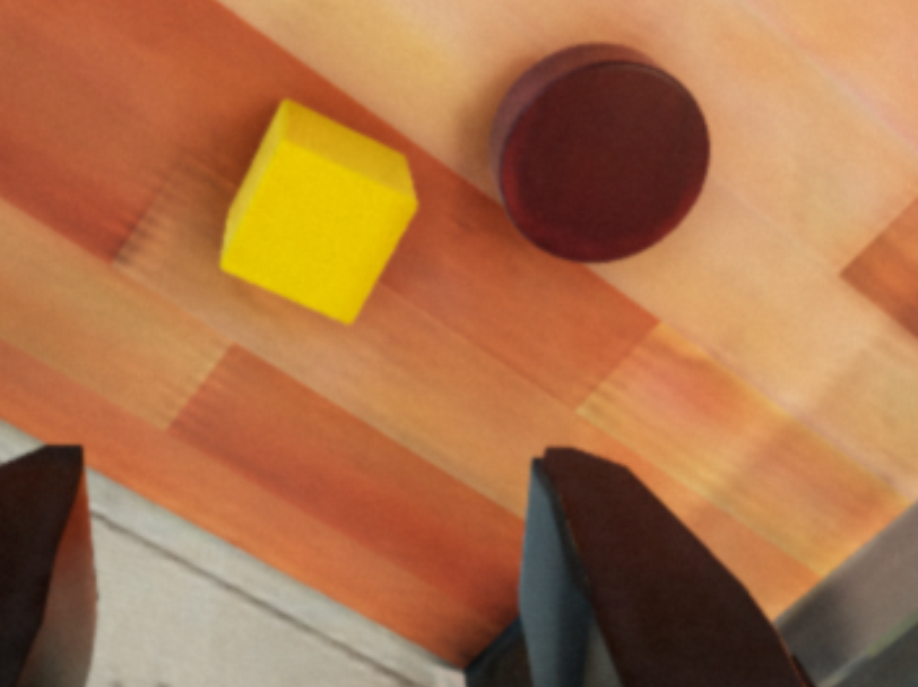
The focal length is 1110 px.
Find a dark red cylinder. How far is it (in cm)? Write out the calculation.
Pixel: (625, 121)
Opposite edges: (519, 231), (673, 76)
Size in pixels = √((673 − 519)² + (231 − 76)²) = 218 px
Actual size ≈ 4.0 cm
Depth = focal length × actual size ÷ size in pixels = 1110 × 4.0 ÷ 218 = 20.4 cm
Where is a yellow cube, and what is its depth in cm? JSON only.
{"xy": [313, 183], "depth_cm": 20.2}
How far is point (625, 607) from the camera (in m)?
0.106
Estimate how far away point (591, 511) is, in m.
0.123
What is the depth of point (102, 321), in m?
0.246
